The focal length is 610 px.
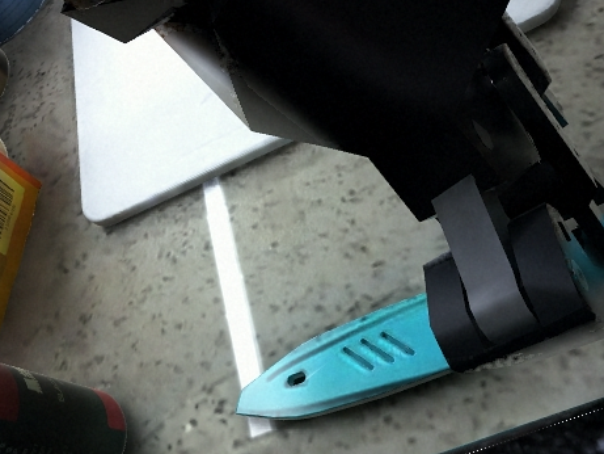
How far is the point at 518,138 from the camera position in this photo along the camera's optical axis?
134 millimetres

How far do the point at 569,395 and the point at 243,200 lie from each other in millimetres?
159

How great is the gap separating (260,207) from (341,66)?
0.615 feet

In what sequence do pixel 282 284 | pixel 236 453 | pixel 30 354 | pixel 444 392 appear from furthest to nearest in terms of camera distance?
pixel 30 354
pixel 282 284
pixel 236 453
pixel 444 392

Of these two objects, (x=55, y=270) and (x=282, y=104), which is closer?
(x=282, y=104)

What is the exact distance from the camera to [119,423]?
0.25m

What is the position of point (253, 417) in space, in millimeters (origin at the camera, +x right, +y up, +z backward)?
(-19, -75, -241)

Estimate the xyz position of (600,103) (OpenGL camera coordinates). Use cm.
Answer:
(11.6, 4.8, -23.8)

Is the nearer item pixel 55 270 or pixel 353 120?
pixel 353 120

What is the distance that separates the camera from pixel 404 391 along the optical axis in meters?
0.22

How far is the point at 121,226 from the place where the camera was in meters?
0.31

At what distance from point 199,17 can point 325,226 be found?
175mm

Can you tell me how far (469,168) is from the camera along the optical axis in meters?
0.11

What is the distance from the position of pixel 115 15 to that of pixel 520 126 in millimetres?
89

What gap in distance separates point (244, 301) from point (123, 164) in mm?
106

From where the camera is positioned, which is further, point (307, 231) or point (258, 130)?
point (307, 231)

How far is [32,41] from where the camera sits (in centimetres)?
41.2

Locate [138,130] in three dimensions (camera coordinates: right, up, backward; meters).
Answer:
(-0.086, 0.051, -0.323)

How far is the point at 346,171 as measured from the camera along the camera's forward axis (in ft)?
0.89

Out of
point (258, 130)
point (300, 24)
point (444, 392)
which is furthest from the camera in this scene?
point (444, 392)

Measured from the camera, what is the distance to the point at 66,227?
32.6 cm

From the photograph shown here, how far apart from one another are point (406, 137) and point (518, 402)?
0.13m

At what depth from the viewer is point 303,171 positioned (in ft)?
0.92
